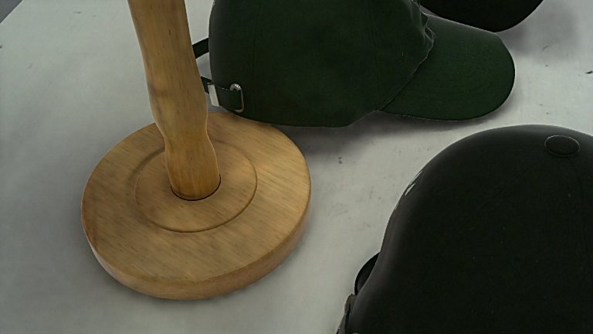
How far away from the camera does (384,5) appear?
1.440 feet

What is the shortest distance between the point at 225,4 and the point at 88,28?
212 mm

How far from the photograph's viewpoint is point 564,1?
0.618 metres

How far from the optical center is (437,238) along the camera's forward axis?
296mm

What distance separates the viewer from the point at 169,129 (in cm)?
37.9

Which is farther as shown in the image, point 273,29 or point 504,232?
point 273,29

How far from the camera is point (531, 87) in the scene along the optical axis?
0.529 metres

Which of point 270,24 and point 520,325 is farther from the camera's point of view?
point 270,24

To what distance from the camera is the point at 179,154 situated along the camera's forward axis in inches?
15.64

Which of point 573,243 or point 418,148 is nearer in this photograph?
point 573,243

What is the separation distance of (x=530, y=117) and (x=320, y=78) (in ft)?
0.588

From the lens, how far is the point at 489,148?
31.0 centimetres

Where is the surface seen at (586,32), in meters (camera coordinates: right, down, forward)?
(0.262, -0.122, 0.581)

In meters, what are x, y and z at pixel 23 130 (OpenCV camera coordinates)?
(-0.219, -0.029, 0.516)

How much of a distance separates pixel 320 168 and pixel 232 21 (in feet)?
0.404

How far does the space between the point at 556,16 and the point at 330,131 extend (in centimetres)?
26.3

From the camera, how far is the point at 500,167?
0.974 ft
